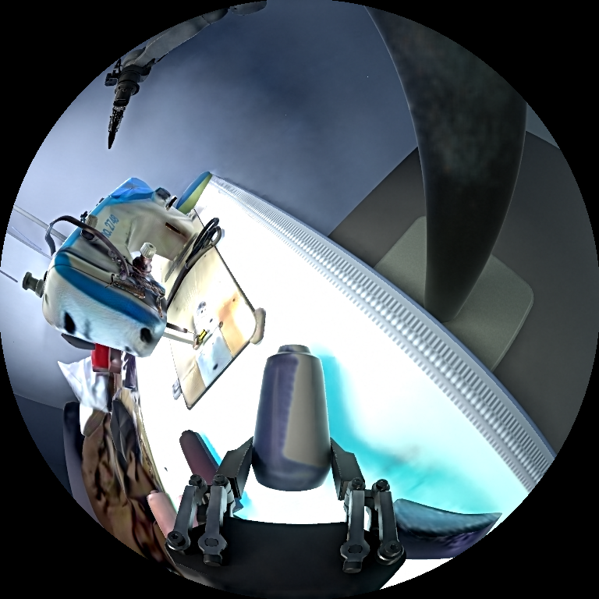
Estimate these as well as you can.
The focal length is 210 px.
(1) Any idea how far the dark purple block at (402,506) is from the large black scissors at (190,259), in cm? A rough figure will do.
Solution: 47 centimeters
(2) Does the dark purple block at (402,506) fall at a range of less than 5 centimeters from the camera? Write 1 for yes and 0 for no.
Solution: 0
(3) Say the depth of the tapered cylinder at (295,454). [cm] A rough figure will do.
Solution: 10 centimeters
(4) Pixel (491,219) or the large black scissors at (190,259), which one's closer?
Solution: pixel (491,219)
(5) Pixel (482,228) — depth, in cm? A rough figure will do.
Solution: 17 centimeters
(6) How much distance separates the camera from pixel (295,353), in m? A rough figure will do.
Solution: 0.15 meters
